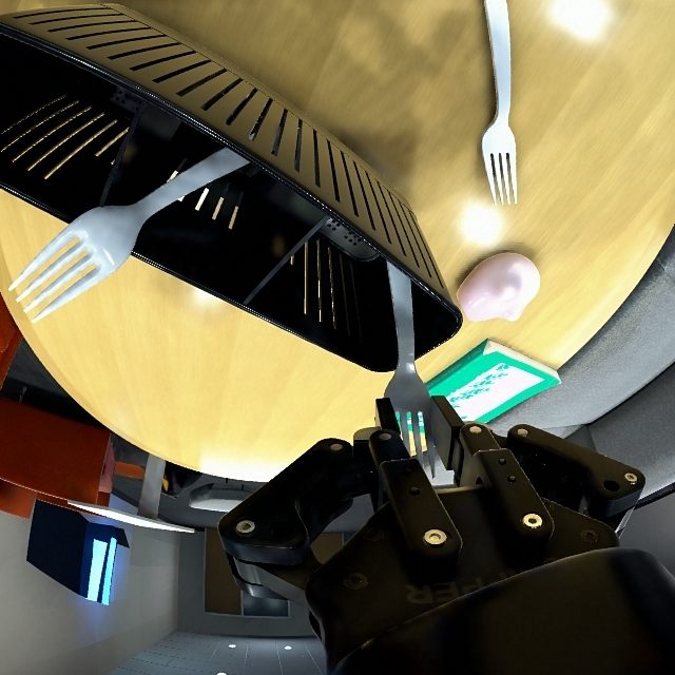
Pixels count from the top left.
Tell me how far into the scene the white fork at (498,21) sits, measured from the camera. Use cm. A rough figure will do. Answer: approximately 11 cm
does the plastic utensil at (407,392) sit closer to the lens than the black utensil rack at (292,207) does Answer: no
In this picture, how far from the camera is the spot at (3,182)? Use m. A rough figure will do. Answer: approximately 0.07 m
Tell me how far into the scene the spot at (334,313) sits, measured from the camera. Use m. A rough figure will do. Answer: approximately 0.19 m
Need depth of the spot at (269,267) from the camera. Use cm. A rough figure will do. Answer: approximately 13 cm
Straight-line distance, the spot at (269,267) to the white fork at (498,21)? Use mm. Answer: approximately 188 mm
